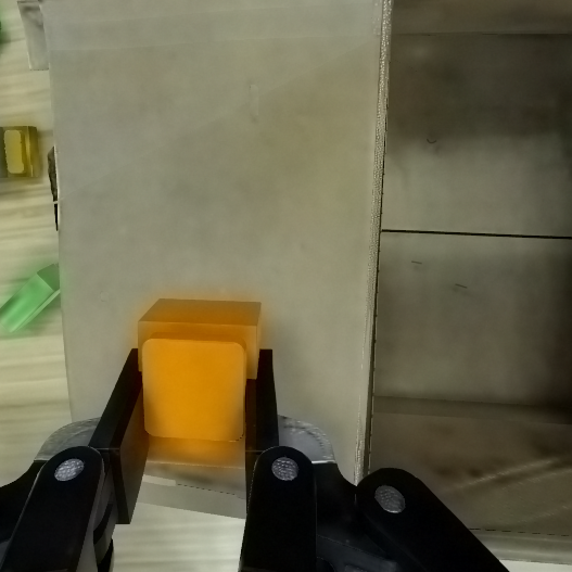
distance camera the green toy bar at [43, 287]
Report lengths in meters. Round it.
0.25 m
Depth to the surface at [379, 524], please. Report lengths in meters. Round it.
0.08 m
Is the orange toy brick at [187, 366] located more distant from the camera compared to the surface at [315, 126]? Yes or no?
No
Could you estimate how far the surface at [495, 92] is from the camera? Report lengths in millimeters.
233 mm
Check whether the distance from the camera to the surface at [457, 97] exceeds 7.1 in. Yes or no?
Yes
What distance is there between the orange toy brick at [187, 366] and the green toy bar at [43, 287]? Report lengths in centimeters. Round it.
19 cm
